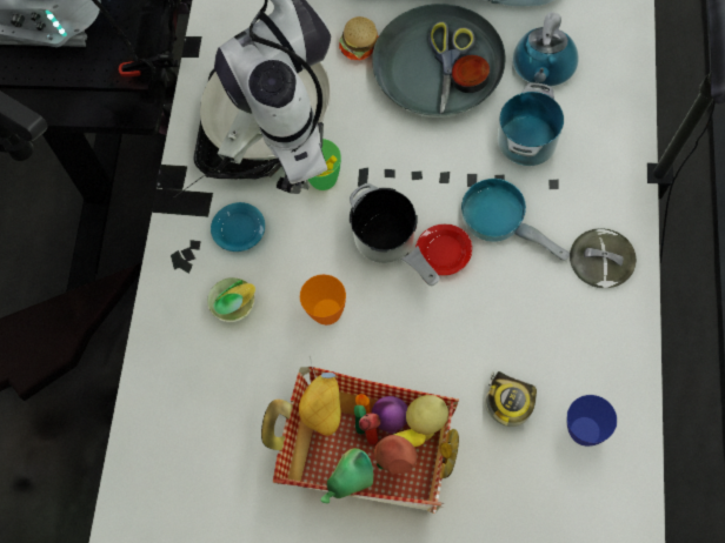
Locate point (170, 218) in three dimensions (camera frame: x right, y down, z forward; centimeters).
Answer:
(-35.1, -9.8, 189.6)

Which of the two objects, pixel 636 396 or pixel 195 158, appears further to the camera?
pixel 195 158

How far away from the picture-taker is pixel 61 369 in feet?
8.452

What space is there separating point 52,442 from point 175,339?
90.4cm

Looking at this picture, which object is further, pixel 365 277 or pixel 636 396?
pixel 365 277

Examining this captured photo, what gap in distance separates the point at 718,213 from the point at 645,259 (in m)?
0.871

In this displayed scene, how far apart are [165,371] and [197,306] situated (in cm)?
12.9

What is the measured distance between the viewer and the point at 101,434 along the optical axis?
253.8 cm

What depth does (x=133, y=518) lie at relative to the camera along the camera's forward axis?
1685mm

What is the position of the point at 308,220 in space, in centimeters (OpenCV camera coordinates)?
(-9.7, -9.2, 187.7)

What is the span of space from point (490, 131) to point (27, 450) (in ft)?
4.597

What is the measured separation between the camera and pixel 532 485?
1667 millimetres

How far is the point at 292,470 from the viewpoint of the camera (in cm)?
164.7

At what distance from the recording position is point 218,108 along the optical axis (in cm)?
195.7

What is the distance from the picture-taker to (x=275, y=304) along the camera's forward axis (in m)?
1.817

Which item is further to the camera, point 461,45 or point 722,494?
point 722,494

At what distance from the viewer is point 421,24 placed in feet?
6.628
